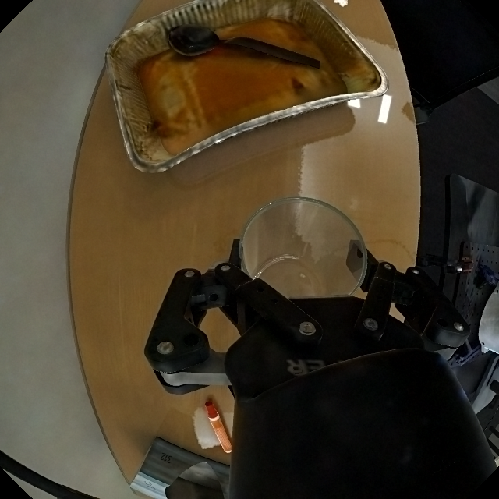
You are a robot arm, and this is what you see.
Q1. Robot: what's my move to the black utensil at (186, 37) in my own frame, on all axes?
A1. left: 13.6 cm; up: 25.6 cm; forward: 19.5 cm

